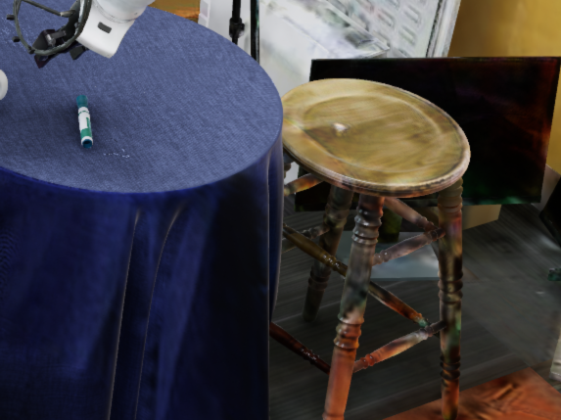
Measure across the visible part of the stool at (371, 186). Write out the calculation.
Real size ≈ 50.8 cm
Opposite edges: (364, 368), (376, 82)
Size in the image = √((376 - 364)² + (368 - 82)²) = 286 px
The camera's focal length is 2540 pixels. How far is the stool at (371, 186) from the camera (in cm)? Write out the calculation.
Distance = focal length × real size / size in the image = 2540 × 50.8 / 286 = 451.2 cm
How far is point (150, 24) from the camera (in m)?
4.32
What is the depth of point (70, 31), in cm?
380.2
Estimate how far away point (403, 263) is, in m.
5.13
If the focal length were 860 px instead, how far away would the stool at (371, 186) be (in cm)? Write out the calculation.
Distance = focal length × real size / size in the image = 860 × 50.8 / 286 = 152.8 cm
